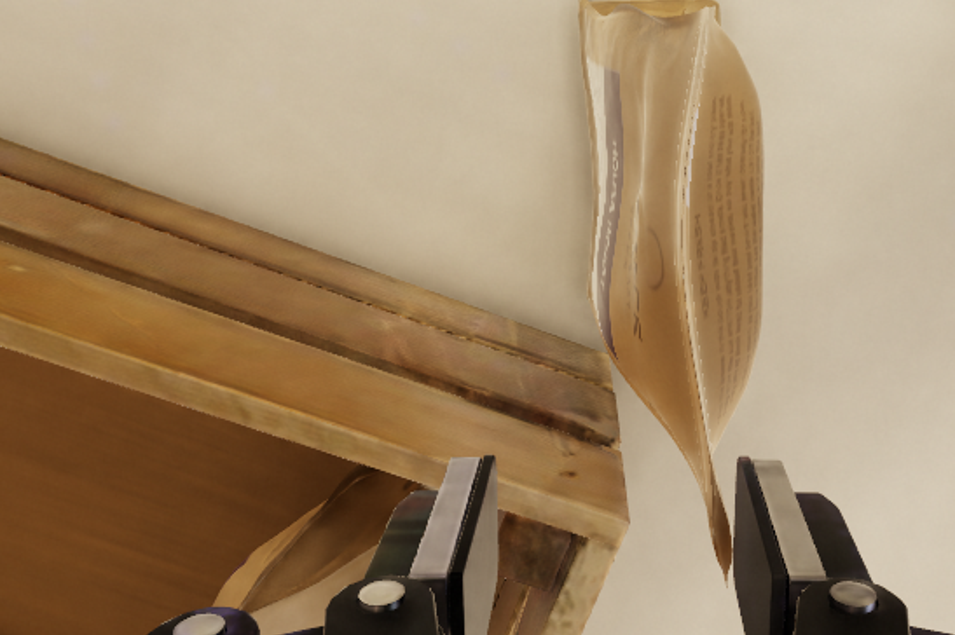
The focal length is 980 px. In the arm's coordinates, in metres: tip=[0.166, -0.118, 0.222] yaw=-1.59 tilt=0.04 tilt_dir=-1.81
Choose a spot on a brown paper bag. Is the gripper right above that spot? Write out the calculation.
Brown paper bag: pixel (639, 102)
Where the gripper would land: (589, 220)
Gap right in the picture ~ 0.013 m
Gap up in the picture ~ 0.055 m
Picture right, in the arm's axes = (cos(yaw), sin(yaw)) = (cos(-1.59), sin(-1.59)) = (-0.019, -1.000)
Picture up, in the arm's axes = (-sin(yaw), cos(yaw)) = (1.000, -0.019)
Move = gap right * picture right + gap up * picture up = 0.013 * (-0.019, -1.000) + 0.055 * (1.000, -0.019) = (0.055, -0.014) m
Target = tip + move = (0.166, -0.118) + (0.055, -0.014) = (0.221, -0.132) m
Length of the move = sqrt(0.055**2 + (-0.014)**2) = 0.057 m
Lined up (within 0.02 m)? 0.057 >= 0.02, so no
